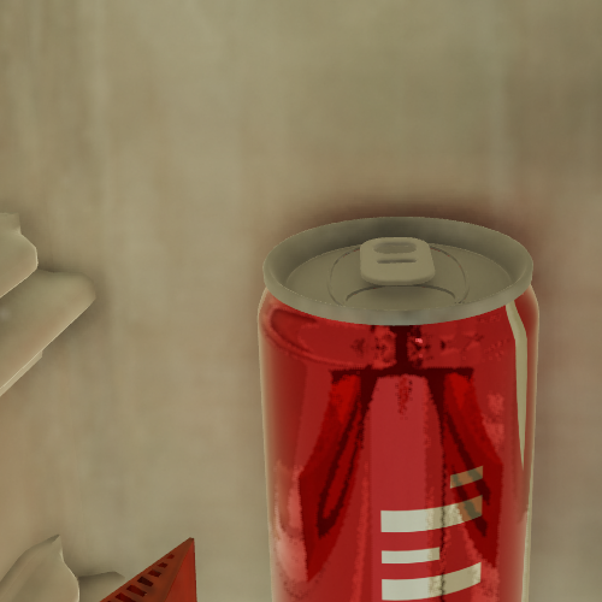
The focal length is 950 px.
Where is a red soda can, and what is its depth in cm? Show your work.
Pixel: (359, 455)
Opposite edges: (263, 433), (534, 433)
Size in pixels = 534 - 263 = 271 px
True size ≈ 5.2 cm
Distance from the camera = focal length · true size / size in pixels = 950 · 5.2 / 271 = 18.2 cm
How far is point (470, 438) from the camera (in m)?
0.172
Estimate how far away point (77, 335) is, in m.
0.236
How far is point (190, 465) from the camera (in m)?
0.248
